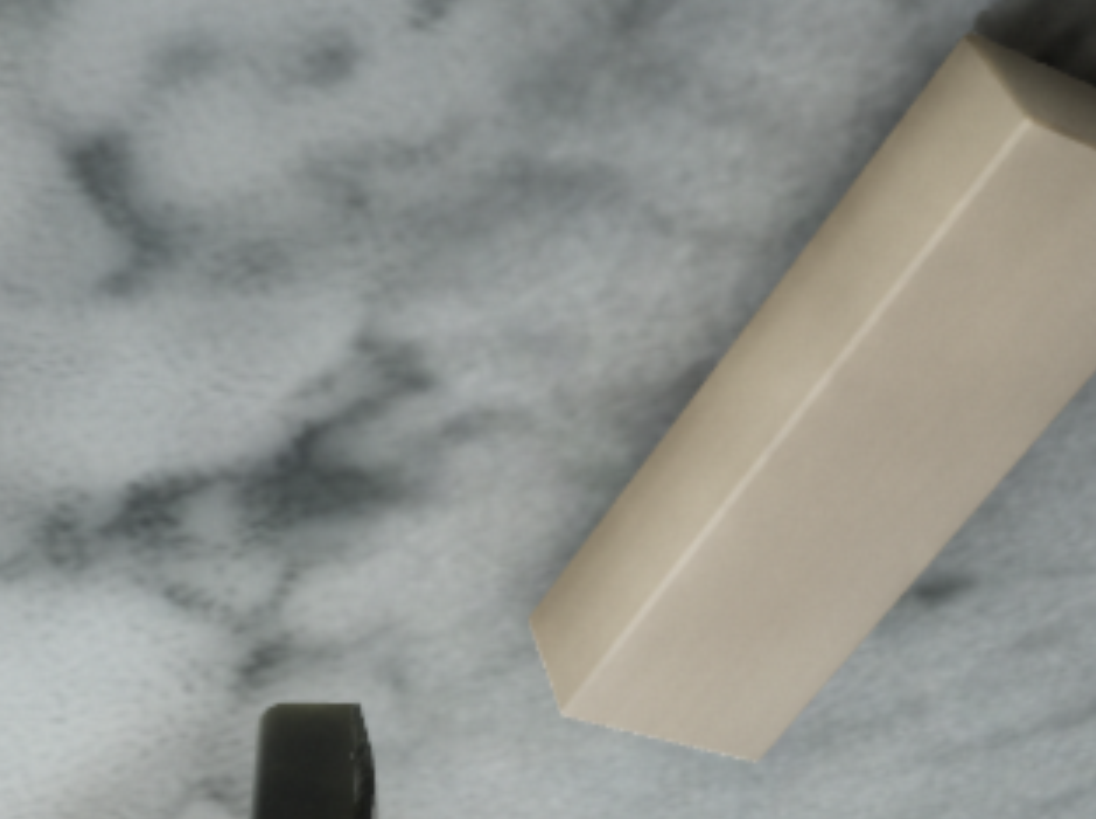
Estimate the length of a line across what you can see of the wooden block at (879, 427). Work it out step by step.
Physical size ≈ 2.8 cm
Edges: (746, 328), (980, 503)
Apparent size = √((980 − 746)² + (503 − 328)²) = 292 px
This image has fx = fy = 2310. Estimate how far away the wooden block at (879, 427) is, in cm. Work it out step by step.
Depth = focal length × physical size / apparent size = 2310 × 2.8 / 292 = 22.2 cm
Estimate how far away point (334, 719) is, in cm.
15.7
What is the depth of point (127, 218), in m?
0.20
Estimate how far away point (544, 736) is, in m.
0.25
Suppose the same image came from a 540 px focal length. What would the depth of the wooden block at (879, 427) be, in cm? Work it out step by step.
Depth = focal length × physical size / apparent size = 540 × 2.8 / 292 = 5.2 cm
